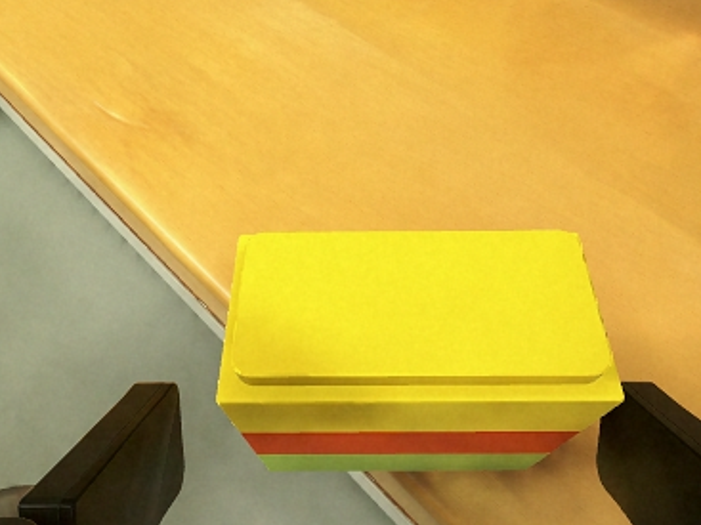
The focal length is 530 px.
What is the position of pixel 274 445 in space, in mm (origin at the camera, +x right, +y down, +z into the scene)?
(-15, 37, 108)

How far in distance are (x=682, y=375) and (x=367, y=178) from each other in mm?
109

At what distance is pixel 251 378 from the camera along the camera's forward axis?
0.08 metres

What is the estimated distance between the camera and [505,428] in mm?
97

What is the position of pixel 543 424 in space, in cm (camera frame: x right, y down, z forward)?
(3.4, 2.9, 9.4)

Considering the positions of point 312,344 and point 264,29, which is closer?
point 312,344

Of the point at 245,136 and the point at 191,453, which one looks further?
the point at 191,453

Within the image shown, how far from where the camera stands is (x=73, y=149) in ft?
0.63

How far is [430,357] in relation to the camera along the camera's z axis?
0.267ft

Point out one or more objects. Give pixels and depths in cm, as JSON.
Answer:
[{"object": "striped toy block", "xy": [346, 438], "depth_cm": 10.3}]

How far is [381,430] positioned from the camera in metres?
0.10

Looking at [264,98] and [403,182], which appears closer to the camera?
[403,182]

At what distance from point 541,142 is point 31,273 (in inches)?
12.59

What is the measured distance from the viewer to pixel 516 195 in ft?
0.58

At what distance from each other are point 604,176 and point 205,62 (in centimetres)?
15.9

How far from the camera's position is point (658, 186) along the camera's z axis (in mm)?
178

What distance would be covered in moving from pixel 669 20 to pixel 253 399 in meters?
0.24

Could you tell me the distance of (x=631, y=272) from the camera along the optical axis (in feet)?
0.53
